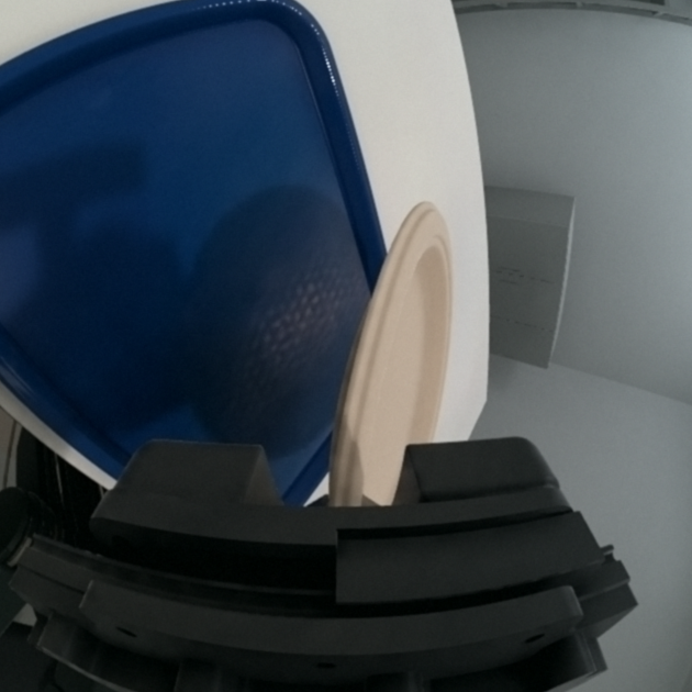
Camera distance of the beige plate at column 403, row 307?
approx. 196 mm
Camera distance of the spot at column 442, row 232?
approx. 177 mm
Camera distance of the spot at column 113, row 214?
approx. 154 mm
